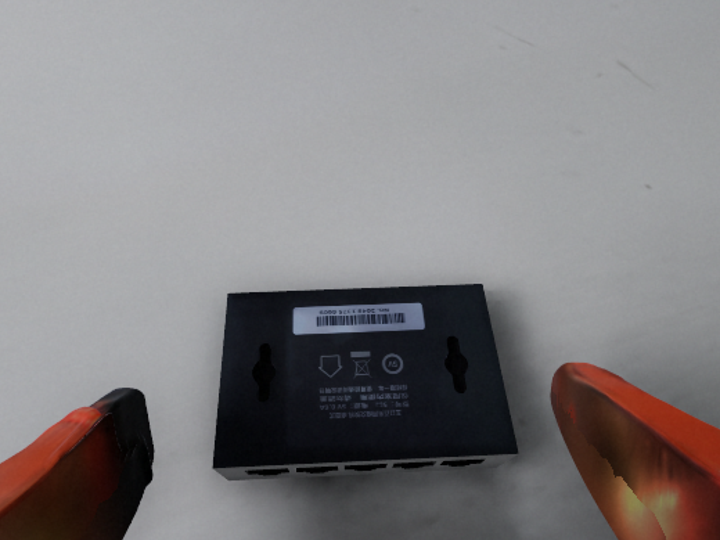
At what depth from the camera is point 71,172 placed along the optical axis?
0.212m

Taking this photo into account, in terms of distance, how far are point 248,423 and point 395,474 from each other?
0.049 metres

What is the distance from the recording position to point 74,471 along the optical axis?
0.296 ft

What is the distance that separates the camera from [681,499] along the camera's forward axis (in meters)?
0.084

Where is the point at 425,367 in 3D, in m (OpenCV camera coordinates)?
(0.019, 0.029, 0.151)

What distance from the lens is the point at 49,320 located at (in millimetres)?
179

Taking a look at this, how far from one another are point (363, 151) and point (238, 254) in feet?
0.239

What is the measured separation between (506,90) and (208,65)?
148mm

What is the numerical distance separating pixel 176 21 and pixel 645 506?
28.8cm

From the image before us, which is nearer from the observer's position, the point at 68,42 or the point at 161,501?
the point at 161,501

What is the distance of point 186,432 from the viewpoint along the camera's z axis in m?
0.162

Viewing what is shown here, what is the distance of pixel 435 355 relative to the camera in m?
0.153

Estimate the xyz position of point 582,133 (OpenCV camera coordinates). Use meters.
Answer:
(0.102, -0.063, 0.232)

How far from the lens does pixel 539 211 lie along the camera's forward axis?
0.209 m

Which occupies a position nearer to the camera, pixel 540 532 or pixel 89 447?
pixel 89 447

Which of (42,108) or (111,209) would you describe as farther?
(42,108)

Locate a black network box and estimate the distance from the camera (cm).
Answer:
[327, 367], 15.0 cm

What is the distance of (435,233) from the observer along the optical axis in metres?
0.202
